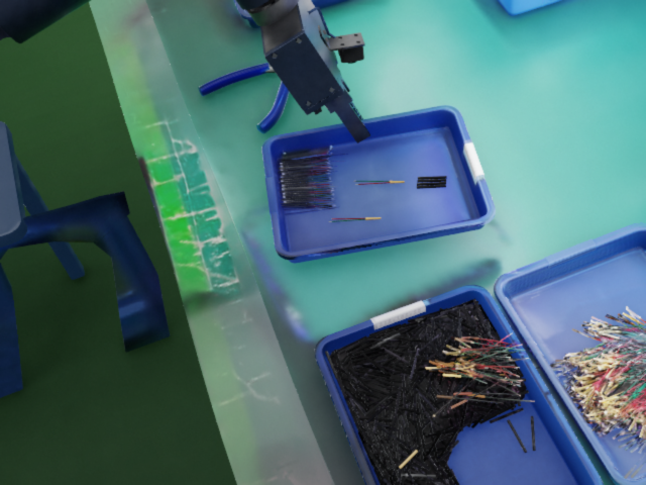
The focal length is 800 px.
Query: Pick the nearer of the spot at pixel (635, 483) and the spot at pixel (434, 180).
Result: The spot at pixel (635, 483).
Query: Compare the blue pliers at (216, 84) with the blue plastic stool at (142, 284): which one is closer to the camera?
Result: The blue pliers.
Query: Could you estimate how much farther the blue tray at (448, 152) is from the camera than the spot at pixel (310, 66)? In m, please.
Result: About 0.125 m.
